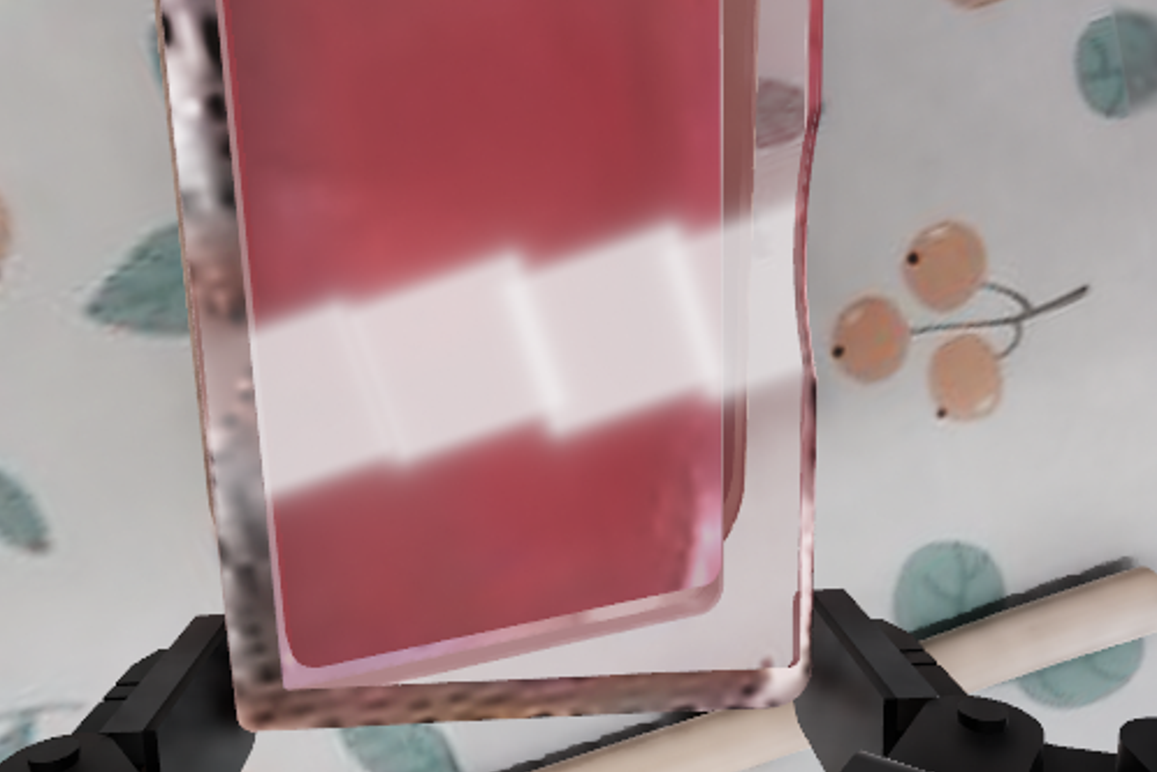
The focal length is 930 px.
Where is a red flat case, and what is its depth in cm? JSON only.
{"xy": [418, 432], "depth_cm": 12.8}
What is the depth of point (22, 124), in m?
0.212
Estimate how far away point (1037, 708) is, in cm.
25.6
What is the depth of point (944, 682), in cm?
11.9
